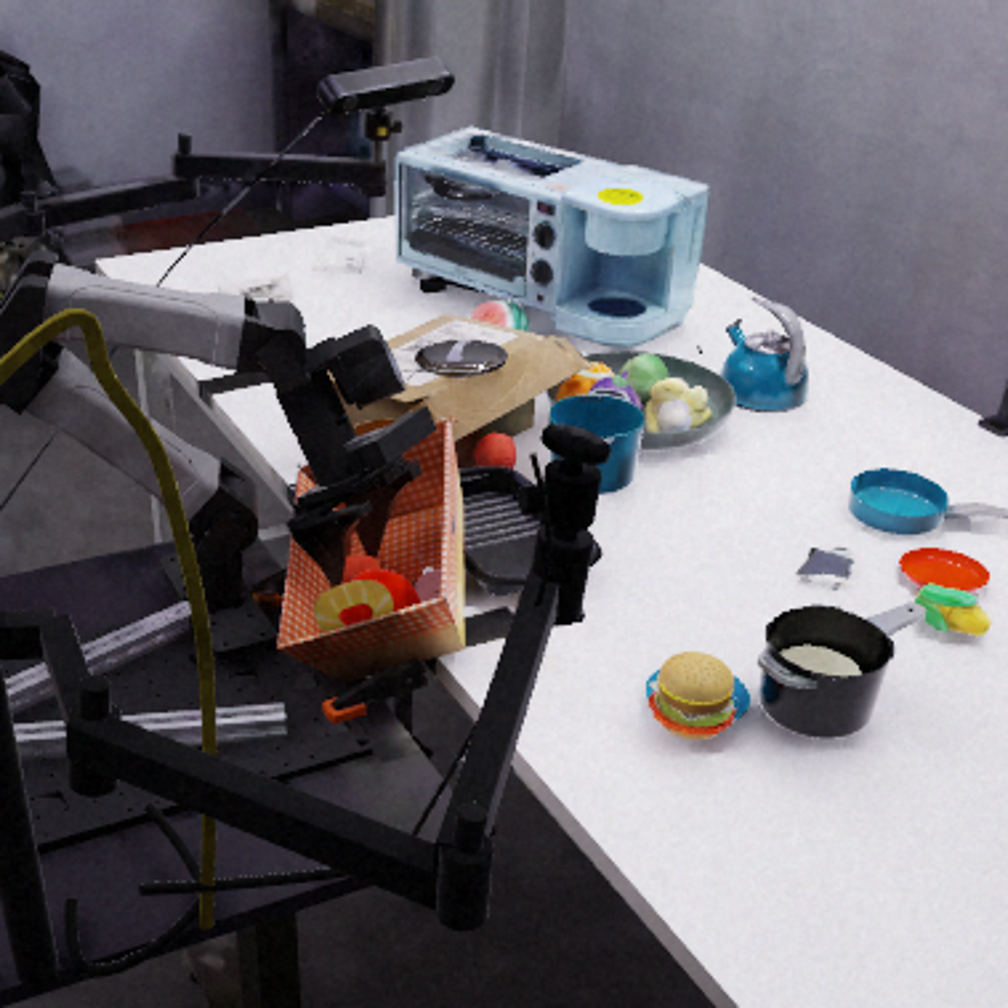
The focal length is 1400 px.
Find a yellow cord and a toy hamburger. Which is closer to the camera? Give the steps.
Yellow cord: at (176, 506), depth ~ 90.8 cm
Toy hamburger: at (679, 684), depth ~ 126.0 cm
Compare the depths: 90.8 < 126.0
Answer: yellow cord
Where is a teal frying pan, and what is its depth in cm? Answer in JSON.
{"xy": [884, 506], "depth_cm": 165.5}
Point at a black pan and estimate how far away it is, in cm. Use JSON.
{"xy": [799, 695], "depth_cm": 127.0}
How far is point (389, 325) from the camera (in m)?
2.089
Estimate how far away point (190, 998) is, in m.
2.010
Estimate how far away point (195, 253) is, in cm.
232.6
